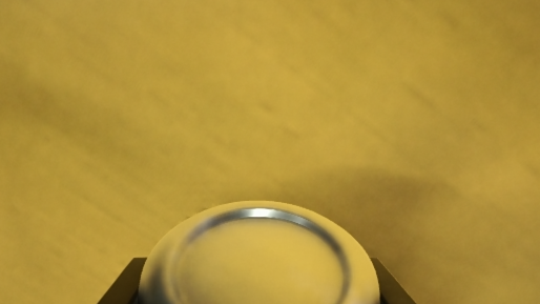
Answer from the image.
[request] Measure the spot at pixel 210,275 to the spot at pixel 100,261, straight line. In mm, please.
[reply] approx. 121 millimetres
[request] Depth of the spot at pixel 100,261 from the viewer? In mm, please.
[reply] approx. 197 millimetres
[request] How do the spot at pixel 102,66 and the spot at pixel 46,251 compare, which is closer to the camera?
[reply] the spot at pixel 102,66
